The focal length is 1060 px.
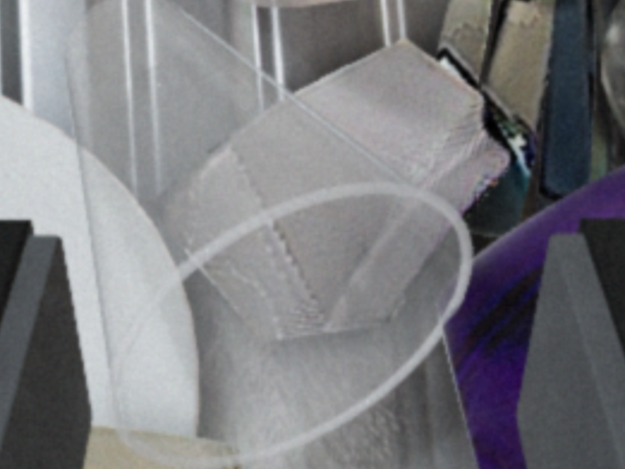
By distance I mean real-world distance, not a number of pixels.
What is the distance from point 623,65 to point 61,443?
0.210 m

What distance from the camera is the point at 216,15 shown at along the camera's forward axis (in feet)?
0.904

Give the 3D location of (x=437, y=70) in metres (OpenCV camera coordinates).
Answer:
(0.031, -0.041, 0.265)

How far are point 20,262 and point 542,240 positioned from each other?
14.2 centimetres

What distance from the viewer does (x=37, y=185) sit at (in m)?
0.248

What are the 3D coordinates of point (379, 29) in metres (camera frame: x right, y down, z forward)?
(0.018, -0.054, 0.278)

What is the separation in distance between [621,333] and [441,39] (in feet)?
0.620

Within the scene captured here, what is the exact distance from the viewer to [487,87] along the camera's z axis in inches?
10.53

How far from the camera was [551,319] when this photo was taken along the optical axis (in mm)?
101

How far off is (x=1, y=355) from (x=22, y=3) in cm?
20.6

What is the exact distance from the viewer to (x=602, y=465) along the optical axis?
8.5 cm

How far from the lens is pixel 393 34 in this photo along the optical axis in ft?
0.909

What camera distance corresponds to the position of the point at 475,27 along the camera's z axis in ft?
0.883

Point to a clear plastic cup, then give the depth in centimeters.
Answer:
(171, 125), 20.1 centimeters

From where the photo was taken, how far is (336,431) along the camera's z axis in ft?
0.871
